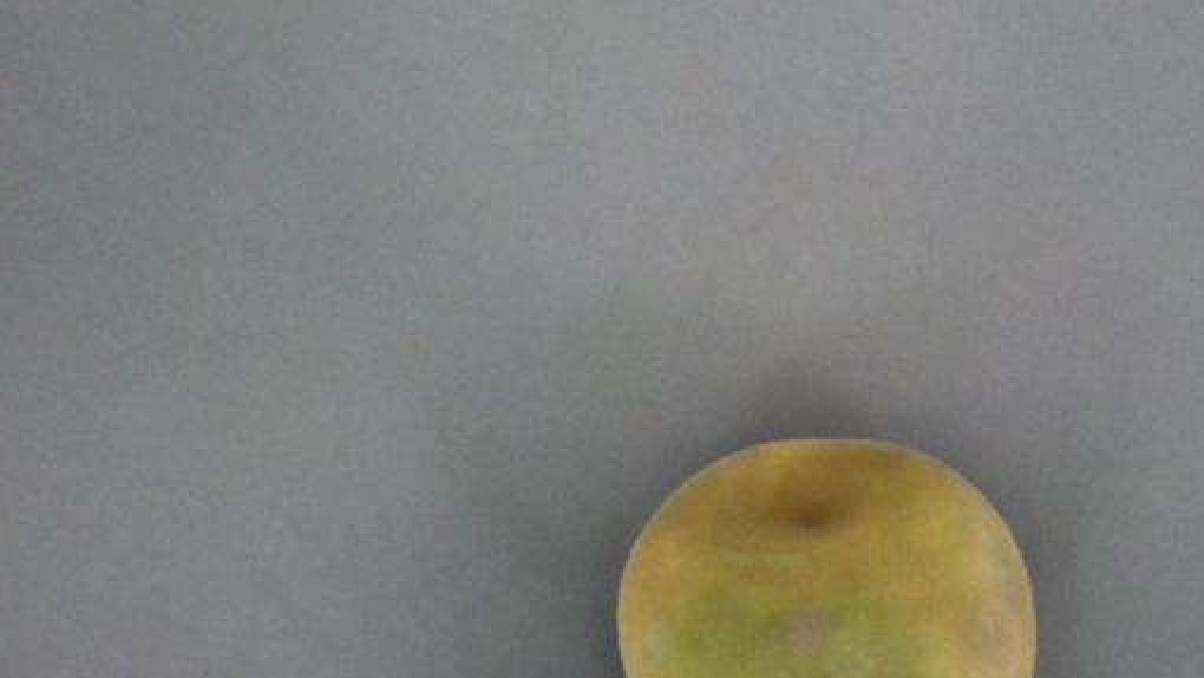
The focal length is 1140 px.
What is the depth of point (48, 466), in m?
0.24
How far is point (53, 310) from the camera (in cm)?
24.4
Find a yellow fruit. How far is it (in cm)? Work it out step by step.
Position in the image: (801, 617)
Opposite edges: (618, 604), (1033, 604)
Apparent span = 1033 - 618 = 415 px
True span ≈ 6.8 cm
Depth = focal length × true span / apparent span = 1140 × 6.8 / 415 = 18.7 cm
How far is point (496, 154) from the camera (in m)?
0.24
